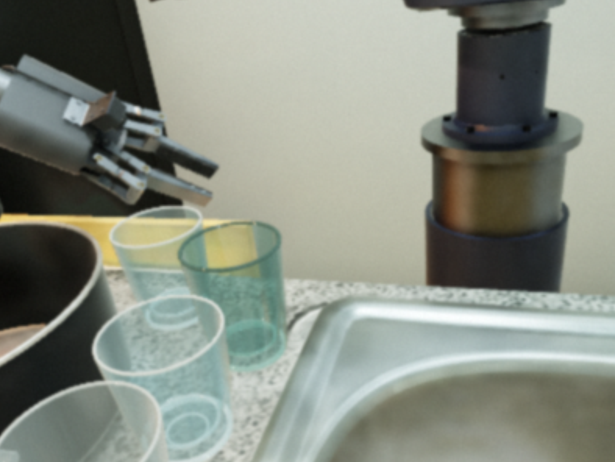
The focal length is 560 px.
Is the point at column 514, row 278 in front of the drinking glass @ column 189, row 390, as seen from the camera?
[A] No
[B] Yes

[A]

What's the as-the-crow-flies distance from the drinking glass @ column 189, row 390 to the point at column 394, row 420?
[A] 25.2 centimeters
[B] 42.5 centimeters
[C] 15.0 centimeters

[C]

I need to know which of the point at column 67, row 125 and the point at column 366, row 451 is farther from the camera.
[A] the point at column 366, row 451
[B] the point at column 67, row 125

[B]

